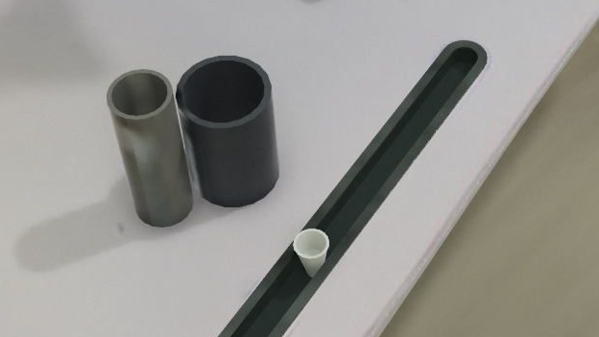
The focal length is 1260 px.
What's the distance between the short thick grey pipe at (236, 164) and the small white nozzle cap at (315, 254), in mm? around 52 millimeters
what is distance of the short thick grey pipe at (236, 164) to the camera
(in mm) around 541 millimeters
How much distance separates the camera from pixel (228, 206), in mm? around 566 millimeters
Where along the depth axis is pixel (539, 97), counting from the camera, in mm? around 609 millimeters
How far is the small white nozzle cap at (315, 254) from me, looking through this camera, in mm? around 546 millimeters
